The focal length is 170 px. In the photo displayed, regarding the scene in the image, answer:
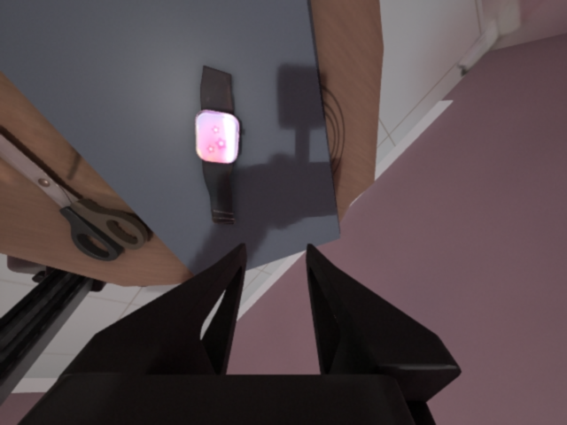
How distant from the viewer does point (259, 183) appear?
0.197 m

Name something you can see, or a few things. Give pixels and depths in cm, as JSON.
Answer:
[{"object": "large scissors", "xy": [89, 221], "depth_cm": 20.0}, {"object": "smartwatch", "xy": [223, 144], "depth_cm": 15.7}]

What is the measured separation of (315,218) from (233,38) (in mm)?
194

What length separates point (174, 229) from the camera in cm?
20.9

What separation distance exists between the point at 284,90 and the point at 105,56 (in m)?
0.133

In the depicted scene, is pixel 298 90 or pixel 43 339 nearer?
pixel 298 90

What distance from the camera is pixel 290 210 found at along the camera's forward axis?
223 mm

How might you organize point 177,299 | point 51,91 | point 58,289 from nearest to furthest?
point 177,299 → point 51,91 → point 58,289

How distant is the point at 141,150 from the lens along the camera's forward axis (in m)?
0.161

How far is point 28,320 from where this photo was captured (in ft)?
1.523

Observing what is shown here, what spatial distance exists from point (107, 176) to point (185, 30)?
144 mm

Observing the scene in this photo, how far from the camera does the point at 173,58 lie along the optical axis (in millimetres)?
133

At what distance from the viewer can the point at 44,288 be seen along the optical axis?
21.13 inches

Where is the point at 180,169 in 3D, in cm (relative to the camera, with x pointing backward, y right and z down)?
(-17.5, -10.4, -4.3)

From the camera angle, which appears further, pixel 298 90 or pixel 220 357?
pixel 298 90

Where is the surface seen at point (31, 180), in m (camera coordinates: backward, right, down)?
(-0.173, -0.252, -0.032)

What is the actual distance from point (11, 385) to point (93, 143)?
2.376ft

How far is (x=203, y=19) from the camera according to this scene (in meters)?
0.125
